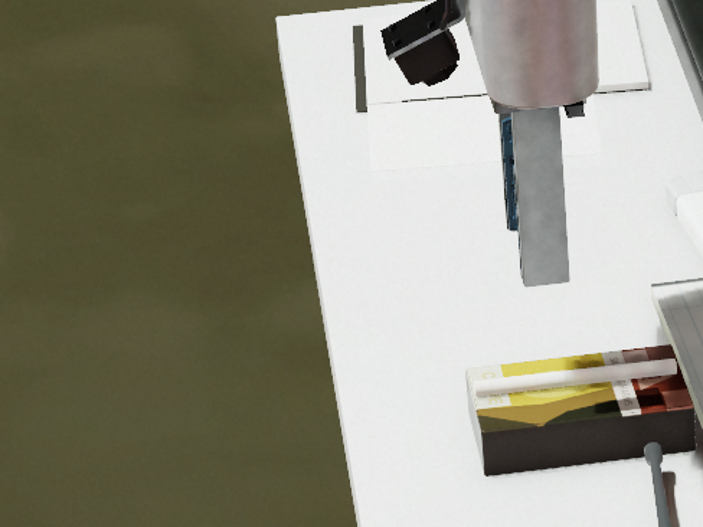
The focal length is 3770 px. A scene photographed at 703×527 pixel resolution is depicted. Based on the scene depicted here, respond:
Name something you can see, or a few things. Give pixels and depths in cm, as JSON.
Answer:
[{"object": "white cigarette", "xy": [638, 370], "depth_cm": 162.4}]

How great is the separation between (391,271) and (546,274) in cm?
22.9

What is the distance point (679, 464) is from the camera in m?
1.61

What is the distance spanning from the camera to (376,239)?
71.61 inches

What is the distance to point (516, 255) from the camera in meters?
1.79

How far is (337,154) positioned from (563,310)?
212 millimetres

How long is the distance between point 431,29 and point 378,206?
0.32m

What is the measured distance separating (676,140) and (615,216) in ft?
0.29

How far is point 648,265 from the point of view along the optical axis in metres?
1.77

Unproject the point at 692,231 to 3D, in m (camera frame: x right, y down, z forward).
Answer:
(0.161, -0.015, 1.779)

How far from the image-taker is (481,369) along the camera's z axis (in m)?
1.65

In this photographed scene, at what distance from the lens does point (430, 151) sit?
1897mm

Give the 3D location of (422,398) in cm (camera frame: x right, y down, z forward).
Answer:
(3.2, 6.0, 167.7)

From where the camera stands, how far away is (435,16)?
154.2 centimetres

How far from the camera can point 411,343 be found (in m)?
1.72
